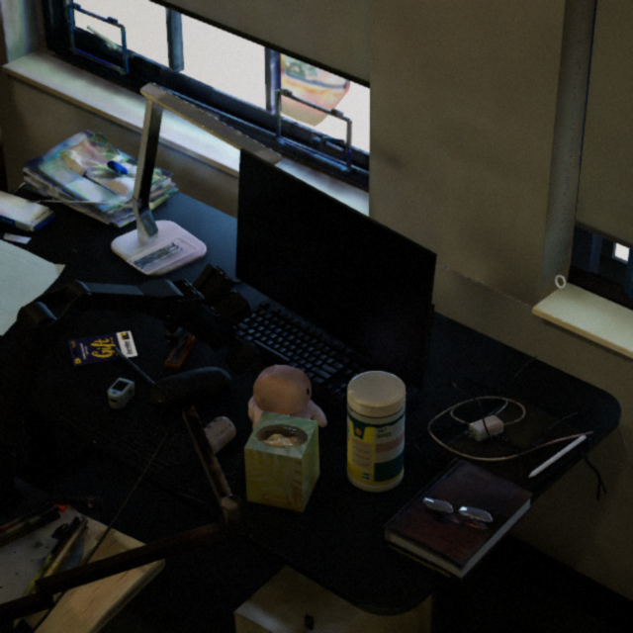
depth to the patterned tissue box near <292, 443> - 10ft
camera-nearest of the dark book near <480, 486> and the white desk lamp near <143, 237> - the dark book
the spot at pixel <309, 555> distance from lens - 10ft
